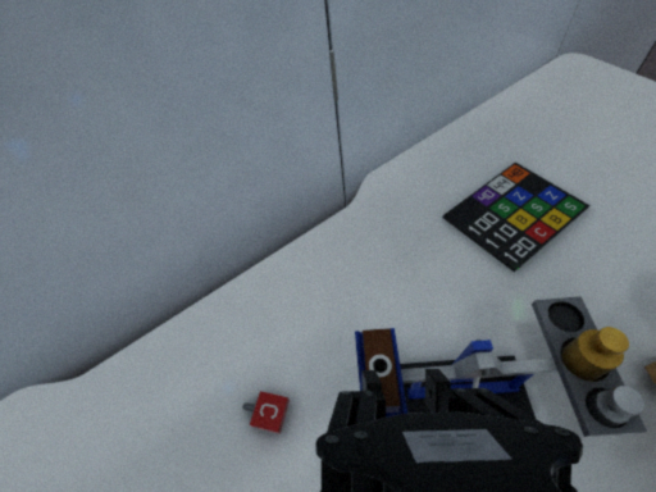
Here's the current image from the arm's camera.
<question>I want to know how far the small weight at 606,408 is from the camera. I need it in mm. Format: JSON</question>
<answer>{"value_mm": 212}</answer>
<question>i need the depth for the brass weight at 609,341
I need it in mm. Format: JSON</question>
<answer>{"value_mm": 206}</answer>
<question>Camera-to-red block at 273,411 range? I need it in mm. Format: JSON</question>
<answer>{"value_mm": 291}</answer>
